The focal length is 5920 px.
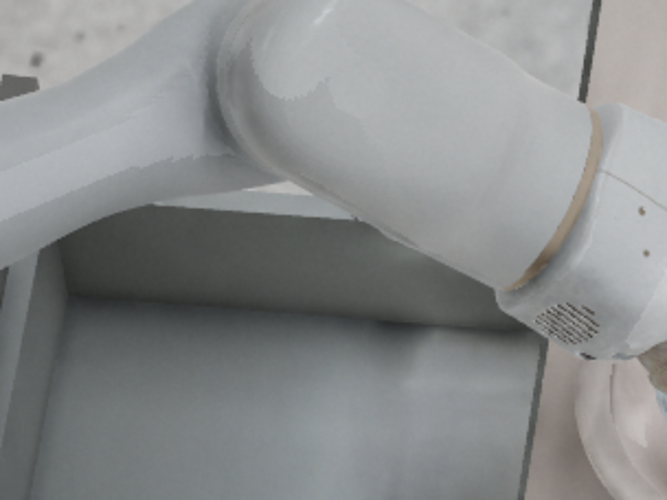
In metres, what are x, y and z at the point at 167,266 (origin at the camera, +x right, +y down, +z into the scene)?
(-0.089, 0.009, 3.193)

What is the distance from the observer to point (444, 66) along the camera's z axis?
86.46 inches

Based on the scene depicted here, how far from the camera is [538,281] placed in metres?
2.25

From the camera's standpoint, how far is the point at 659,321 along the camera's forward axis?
2.25 metres

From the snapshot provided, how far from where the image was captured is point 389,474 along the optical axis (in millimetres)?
3183

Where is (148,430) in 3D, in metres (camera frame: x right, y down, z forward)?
(-0.100, 0.098, 3.201)

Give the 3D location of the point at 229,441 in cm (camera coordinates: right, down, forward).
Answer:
(-5.6, 10.4, 319.6)

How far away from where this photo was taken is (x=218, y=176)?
2239mm

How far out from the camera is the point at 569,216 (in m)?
2.23

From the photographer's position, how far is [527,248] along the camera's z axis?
2.24m

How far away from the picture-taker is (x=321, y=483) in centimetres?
318.2

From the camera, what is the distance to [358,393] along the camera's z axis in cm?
320.5
